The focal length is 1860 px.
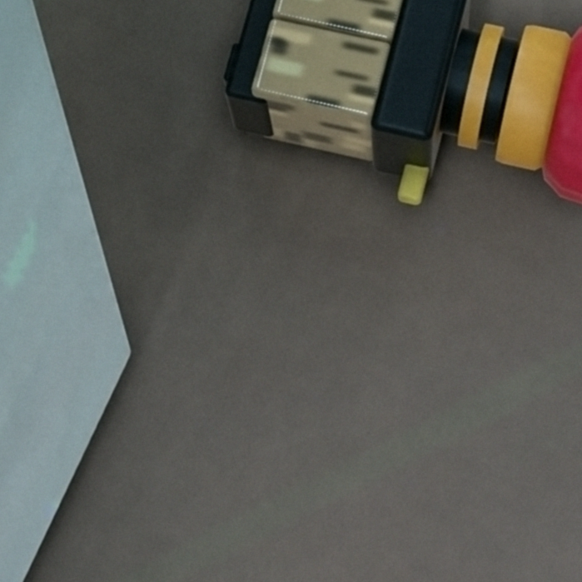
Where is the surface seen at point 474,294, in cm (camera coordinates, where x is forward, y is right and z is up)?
(40.4, 4.0, -0.1)

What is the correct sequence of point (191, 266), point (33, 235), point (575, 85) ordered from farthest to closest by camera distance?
point (191, 266) → point (575, 85) → point (33, 235)

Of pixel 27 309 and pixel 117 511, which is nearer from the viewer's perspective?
pixel 27 309

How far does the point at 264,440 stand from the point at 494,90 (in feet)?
0.29

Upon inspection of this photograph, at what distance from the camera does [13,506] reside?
1.097 ft

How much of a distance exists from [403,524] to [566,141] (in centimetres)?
8.6

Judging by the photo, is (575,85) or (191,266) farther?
(191,266)

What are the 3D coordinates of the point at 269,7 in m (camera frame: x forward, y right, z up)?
(0.393, -0.005, 0.060)

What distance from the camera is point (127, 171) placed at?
411 millimetres

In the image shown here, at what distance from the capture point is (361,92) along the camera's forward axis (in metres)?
0.38

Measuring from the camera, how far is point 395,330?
1.318ft

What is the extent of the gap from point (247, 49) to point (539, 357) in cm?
9.1

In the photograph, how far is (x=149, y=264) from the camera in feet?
1.33

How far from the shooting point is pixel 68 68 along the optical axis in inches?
16.44

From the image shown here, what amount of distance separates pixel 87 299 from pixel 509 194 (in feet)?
0.40

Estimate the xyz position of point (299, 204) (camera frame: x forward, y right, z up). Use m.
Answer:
(0.409, 0.002, 0.019)

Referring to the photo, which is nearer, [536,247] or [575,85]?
[575,85]

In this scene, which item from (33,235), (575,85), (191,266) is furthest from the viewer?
(191,266)

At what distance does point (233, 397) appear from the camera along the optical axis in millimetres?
397

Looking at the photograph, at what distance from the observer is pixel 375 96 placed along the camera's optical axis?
0.38 meters

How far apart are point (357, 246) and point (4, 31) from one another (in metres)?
0.20

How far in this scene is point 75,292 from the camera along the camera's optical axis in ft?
1.02

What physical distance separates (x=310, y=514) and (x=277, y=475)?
0.01m
